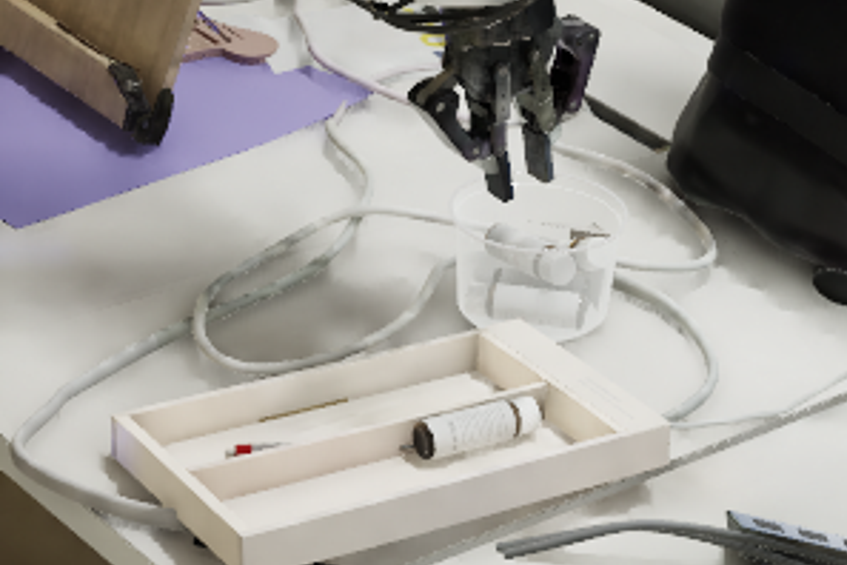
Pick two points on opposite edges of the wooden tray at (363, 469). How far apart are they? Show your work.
Physical span ≈ 29.1 cm
Edge pixels: (160, 502), (627, 391)
Span in pixels = √((627 - 160)² + (502 - 391)²) = 480 px
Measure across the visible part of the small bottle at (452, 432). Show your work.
Physical span ≈ 6.5 cm
Edge pixels: (414, 442), (518, 416)
Span in pixels = √((518 - 414)² + (442 - 416)²) = 107 px
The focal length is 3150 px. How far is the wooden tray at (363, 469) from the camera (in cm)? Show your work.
Distance = focal length × physical span / span in pixels = 3150 × 29.1 / 480 = 191.0 cm
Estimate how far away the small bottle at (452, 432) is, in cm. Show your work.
Distance = focal length × physical span / span in pixels = 3150 × 6.5 / 107 = 191.4 cm
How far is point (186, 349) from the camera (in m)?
2.006
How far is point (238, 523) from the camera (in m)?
1.750
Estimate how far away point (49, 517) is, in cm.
310.7
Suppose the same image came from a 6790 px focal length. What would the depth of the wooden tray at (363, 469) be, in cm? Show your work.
Distance = focal length × physical span / span in pixels = 6790 × 29.1 / 480 = 411.6 cm
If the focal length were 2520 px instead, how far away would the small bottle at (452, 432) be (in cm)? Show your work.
Distance = focal length × physical span / span in pixels = 2520 × 6.5 / 107 = 153.1 cm
